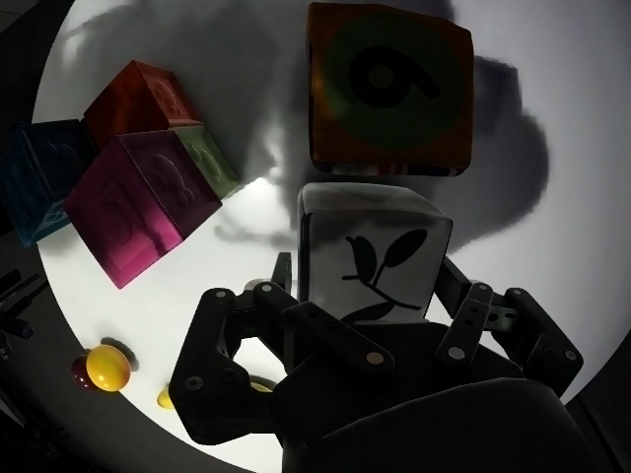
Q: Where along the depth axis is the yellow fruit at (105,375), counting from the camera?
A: ~9.3 inches
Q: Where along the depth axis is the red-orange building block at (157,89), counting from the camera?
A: ~5.6 inches
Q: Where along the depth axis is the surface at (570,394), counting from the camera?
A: ~13.6 inches
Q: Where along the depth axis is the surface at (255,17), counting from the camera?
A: ~6.2 inches
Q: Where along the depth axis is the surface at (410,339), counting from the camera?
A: ~3.5 inches
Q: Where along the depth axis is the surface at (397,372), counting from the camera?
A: ~2.9 inches
